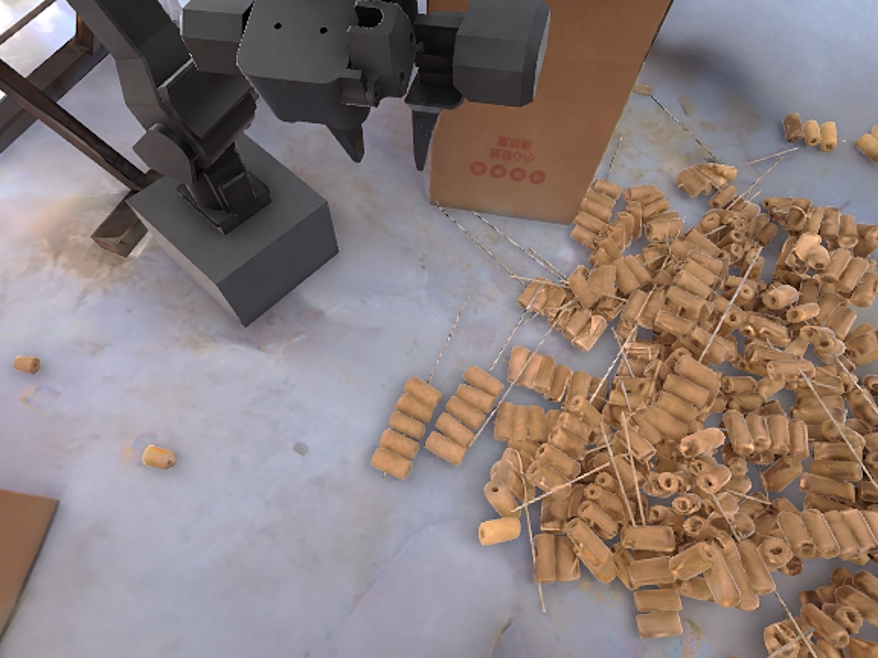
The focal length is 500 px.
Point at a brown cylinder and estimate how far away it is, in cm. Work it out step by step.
Position in the image: (793, 122)
Opposite edges: (783, 125), (845, 141)
Size in the image = √((845 - 783)² + (141 - 125)²) = 64 px
Real size ≈ 9.6 cm
Distance = focal length × real size / size in the image = 500 × 9.6 / 64 = 75.0 cm
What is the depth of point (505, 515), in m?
0.485
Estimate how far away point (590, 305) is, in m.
0.581
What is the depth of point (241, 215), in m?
0.497
